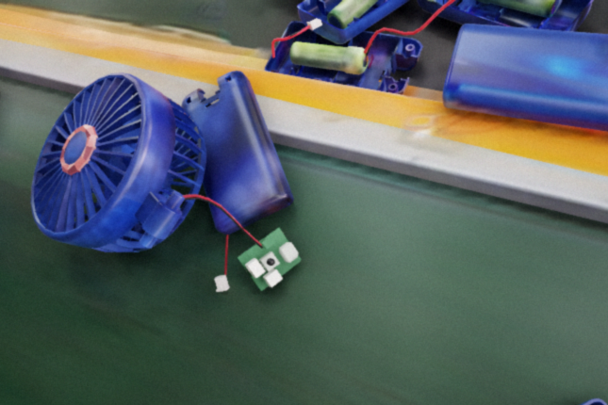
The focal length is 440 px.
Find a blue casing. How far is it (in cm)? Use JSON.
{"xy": [524, 84], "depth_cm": 19.8}
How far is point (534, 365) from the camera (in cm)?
17.4
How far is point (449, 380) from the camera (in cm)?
17.9
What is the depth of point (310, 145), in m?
0.24
